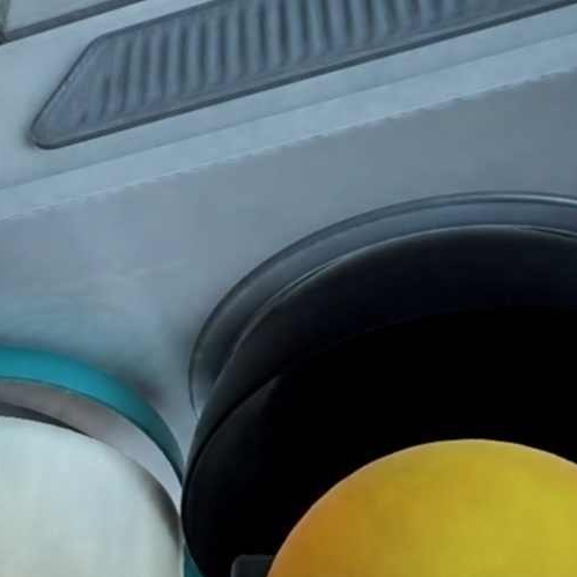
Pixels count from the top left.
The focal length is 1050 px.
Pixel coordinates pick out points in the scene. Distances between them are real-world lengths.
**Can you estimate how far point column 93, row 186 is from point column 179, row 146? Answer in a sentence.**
Point column 93, row 186 lies at a distance from point column 179, row 146 of about 1.0 in.

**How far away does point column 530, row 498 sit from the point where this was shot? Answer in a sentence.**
Point column 530, row 498 appears at a camera distance of 5.1 in.

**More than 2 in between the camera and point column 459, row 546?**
Yes

